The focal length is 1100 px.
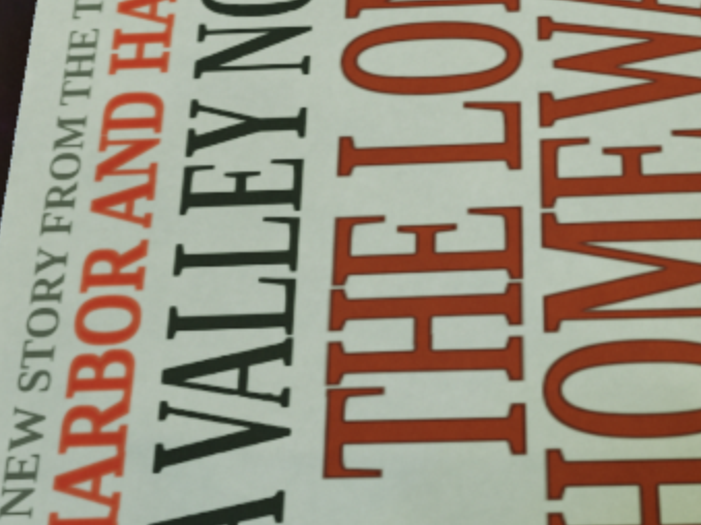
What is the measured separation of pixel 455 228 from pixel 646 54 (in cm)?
3.1

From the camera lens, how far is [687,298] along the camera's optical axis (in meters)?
0.116

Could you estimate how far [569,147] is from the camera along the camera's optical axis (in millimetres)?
124

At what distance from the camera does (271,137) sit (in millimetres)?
130

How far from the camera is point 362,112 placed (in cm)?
12.9

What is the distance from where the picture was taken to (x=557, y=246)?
0.120 m

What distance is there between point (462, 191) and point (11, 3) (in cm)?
9.2

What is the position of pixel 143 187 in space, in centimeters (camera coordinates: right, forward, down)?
(-2.3, 13.0, -0.9)

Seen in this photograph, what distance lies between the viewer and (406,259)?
0.402 ft

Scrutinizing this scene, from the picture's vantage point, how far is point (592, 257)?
0.119 meters

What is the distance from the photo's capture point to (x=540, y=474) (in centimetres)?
11.2

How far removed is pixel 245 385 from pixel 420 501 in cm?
2.3

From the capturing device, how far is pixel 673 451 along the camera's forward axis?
4.36 inches

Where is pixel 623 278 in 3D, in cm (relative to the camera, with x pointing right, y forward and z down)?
(3.0, 11.8, 0.2)

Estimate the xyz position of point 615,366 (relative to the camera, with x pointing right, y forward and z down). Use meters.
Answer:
(0.028, 0.115, 0.011)

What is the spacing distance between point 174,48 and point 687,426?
75mm

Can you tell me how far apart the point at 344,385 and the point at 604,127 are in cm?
4.2
